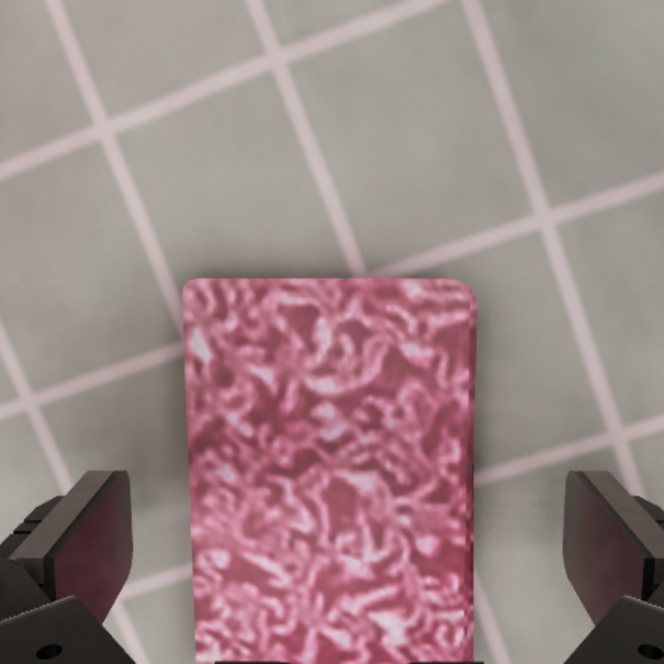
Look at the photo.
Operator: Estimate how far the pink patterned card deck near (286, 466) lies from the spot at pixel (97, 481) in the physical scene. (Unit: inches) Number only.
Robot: 1.4
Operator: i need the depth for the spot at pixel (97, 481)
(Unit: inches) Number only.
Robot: 5.3
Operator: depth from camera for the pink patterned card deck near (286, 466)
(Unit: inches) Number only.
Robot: 5.9
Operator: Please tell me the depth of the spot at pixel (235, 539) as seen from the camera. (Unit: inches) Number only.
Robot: 6.1
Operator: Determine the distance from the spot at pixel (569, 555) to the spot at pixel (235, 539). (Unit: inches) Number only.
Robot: 2.6
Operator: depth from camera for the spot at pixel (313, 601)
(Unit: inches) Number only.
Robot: 6.1
